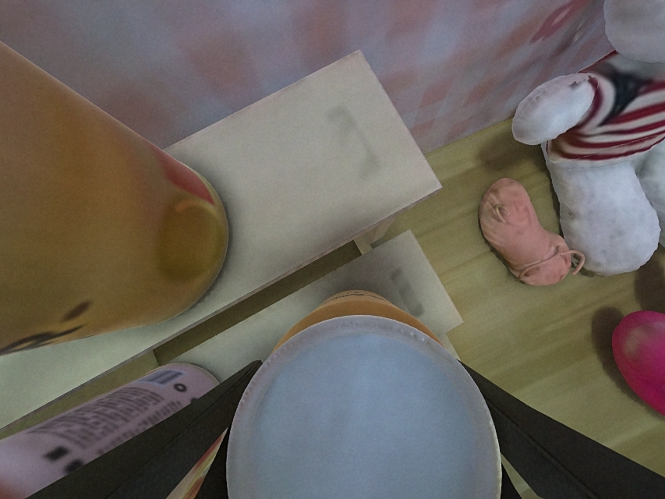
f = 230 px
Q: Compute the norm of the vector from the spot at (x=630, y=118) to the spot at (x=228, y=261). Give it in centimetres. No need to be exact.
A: 30 centimeters.
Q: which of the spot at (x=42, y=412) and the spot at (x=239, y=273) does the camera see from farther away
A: The spot at (x=42, y=412).
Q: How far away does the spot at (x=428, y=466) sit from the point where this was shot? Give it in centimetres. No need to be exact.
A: 5 centimeters.
